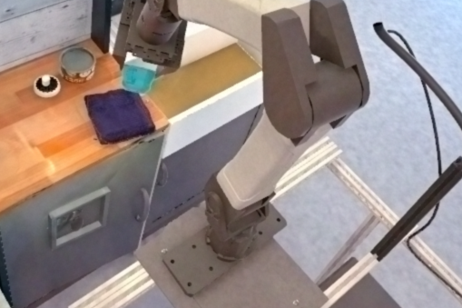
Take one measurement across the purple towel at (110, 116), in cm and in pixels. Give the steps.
True size ≈ 10.3 cm
Endpoints: (91, 122), (147, 106)
Size in pixels = sqrt((147 - 91)^2 + (122 - 106)^2) = 58 px
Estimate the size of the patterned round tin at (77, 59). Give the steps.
True size ≈ 7.1 cm
Endpoints: (77, 46), (77, 83)
Size in pixels = 83 - 46 = 37 px
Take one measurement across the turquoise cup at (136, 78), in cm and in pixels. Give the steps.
True size ≈ 5.0 cm
Endpoints: (122, 76), (152, 82)
Size in pixels = sqrt((152 - 122)^2 + (82 - 76)^2) = 31 px
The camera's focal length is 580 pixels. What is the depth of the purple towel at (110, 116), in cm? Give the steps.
Depth = focal length * true size / size in pixels = 580 * 10.3 / 58 = 103.0 cm
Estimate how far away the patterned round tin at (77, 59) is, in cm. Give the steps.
Depth = focal length * true size / size in pixels = 580 * 7.1 / 37 = 111.3 cm
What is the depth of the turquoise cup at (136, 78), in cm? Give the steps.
Depth = focal length * true size / size in pixels = 580 * 5.0 / 31 = 93.5 cm
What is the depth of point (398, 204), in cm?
164.7
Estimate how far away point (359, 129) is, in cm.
181.1
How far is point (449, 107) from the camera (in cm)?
70.9
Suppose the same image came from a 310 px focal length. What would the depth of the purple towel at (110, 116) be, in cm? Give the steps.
Depth = focal length * true size / size in pixels = 310 * 10.3 / 58 = 55.1 cm
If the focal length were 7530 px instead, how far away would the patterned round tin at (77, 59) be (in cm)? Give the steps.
Depth = focal length * true size / size in pixels = 7530 * 7.1 / 37 = 1444.9 cm
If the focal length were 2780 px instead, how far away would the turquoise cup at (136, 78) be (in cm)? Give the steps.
Depth = focal length * true size / size in pixels = 2780 * 5.0 / 31 = 448.4 cm
